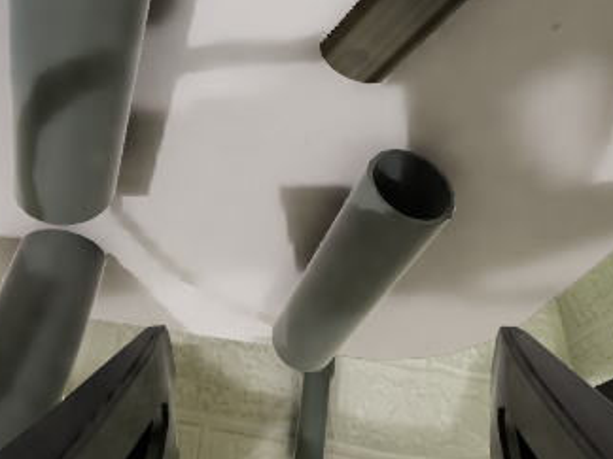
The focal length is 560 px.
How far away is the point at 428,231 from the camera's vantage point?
149 mm

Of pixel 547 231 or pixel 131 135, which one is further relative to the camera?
pixel 547 231

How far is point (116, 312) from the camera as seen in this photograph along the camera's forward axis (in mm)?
247

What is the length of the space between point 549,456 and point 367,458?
17.20 inches

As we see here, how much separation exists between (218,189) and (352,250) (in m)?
0.047

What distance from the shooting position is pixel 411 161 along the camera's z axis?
16.2 cm

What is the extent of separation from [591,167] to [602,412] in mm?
113

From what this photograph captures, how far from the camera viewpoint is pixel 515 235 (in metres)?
0.195

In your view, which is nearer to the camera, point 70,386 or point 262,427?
point 70,386

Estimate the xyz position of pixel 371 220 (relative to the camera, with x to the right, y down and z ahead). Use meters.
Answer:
(0.017, -0.003, 0.151)

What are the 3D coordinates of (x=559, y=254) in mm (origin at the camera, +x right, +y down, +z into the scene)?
(90, 7, 204)

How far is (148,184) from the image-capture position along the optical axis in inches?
6.95

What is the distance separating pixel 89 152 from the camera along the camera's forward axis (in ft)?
0.424

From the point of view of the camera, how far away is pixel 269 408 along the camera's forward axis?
0.459 meters

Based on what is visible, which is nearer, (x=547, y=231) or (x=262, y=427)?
(x=547, y=231)

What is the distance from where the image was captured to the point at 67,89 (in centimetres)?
11.1

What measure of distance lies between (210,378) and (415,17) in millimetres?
374

